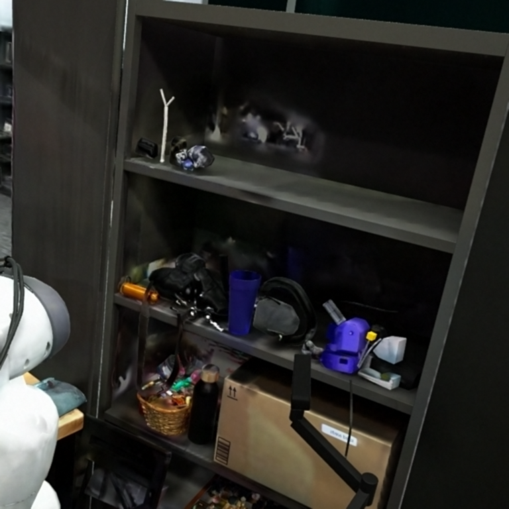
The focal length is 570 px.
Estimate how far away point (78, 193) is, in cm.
158.9
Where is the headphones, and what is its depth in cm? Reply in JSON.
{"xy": [280, 319], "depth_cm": 139.5}
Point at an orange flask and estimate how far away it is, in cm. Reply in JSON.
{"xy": [136, 293], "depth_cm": 157.8}
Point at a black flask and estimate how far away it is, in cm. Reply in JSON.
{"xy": [203, 387], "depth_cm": 158.2}
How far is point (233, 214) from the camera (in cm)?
186.6
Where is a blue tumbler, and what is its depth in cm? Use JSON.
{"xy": [238, 311], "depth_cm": 145.0}
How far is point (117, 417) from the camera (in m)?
1.70
